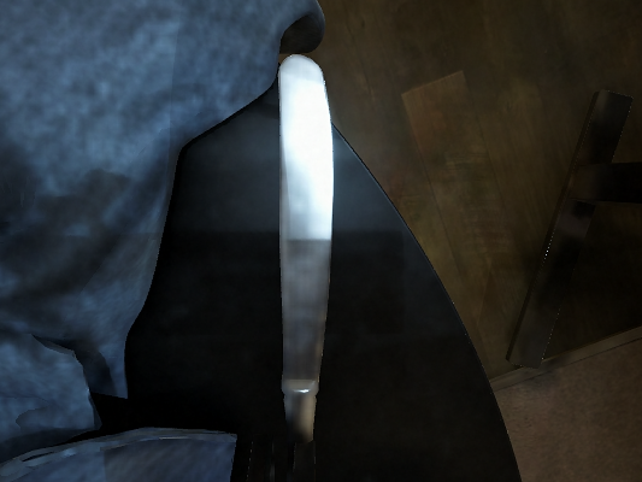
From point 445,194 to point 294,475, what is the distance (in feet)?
2.910

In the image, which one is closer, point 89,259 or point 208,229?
point 89,259

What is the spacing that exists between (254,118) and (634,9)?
111.8 cm

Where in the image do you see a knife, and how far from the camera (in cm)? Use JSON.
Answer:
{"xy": [301, 239], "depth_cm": 12.2}

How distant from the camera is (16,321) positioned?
14.1 centimetres

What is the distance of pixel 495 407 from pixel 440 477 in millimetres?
49

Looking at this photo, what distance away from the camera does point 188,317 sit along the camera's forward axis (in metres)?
0.192

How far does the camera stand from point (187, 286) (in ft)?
0.622

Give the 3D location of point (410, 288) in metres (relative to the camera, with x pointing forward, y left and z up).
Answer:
(0.197, -0.045, -0.024)

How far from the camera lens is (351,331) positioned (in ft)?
0.652

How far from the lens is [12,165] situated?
124 mm

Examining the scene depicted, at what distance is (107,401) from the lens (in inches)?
7.73

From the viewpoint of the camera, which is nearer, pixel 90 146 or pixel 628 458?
pixel 90 146

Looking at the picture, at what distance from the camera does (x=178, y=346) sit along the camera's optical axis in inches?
7.64

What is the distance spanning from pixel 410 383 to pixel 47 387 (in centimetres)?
16.7

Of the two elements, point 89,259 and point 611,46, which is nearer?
point 89,259

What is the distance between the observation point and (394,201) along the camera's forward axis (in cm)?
92.8

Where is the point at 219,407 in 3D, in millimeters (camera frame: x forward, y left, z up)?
(201, 53, -88)
